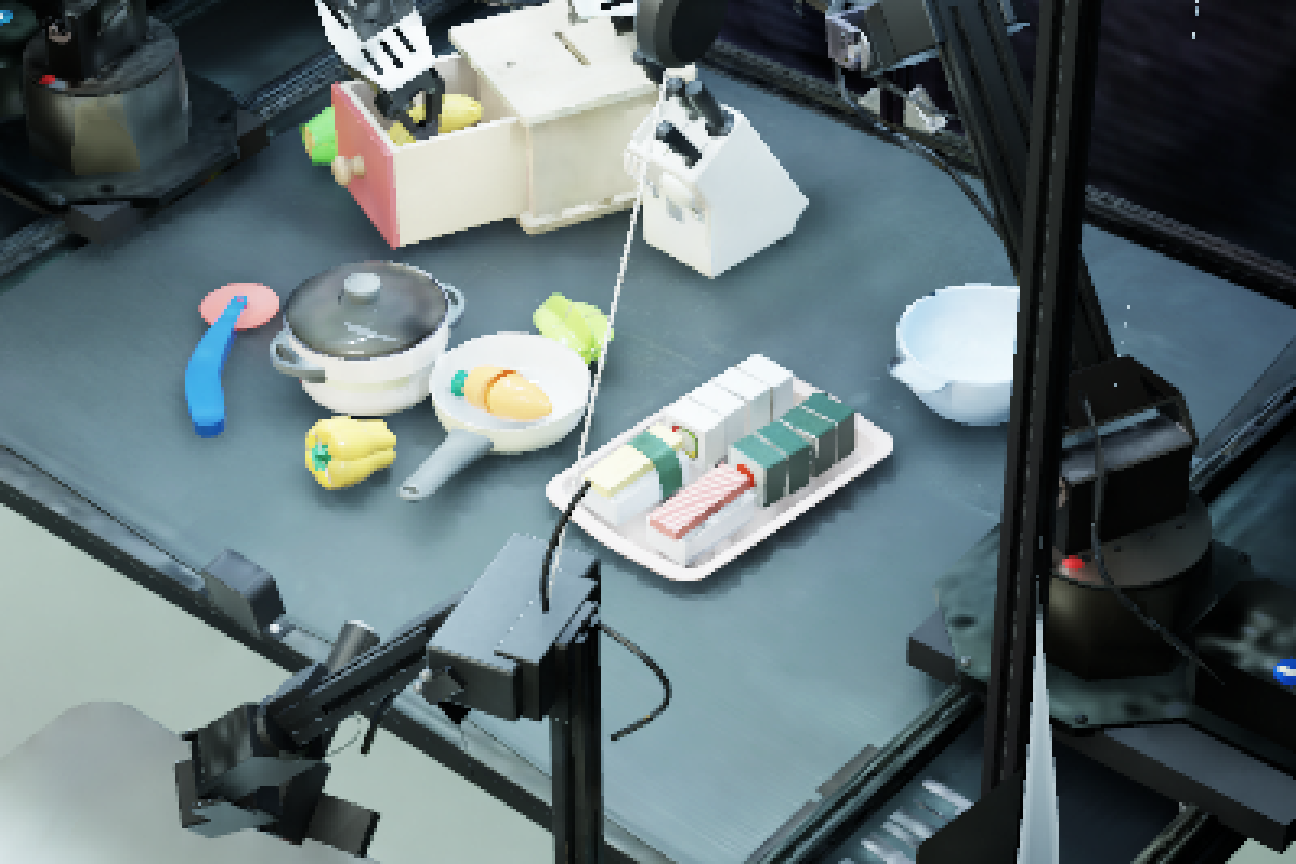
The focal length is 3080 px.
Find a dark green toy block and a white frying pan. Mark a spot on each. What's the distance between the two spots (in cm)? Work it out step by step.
Dark green toy block: at (764, 462), depth ≈ 210.8 cm
White frying pan: at (547, 368), depth ≈ 225.2 cm
Offset in the image plane ≈ 15.9 cm
Depth offset = 225.2 - 210.8 = 14.4 cm
Straight-line distance = sqrt(offset in the image plane^2 + depth offset^2) = sqrt(15.9^2 + 14.4^2) = 21.5 cm
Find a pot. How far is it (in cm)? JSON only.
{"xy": [362, 391], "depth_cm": 221.4}
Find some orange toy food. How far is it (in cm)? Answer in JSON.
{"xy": [475, 394], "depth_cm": 220.8}
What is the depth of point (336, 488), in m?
2.171
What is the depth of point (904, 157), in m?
2.473
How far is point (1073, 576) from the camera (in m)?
1.883
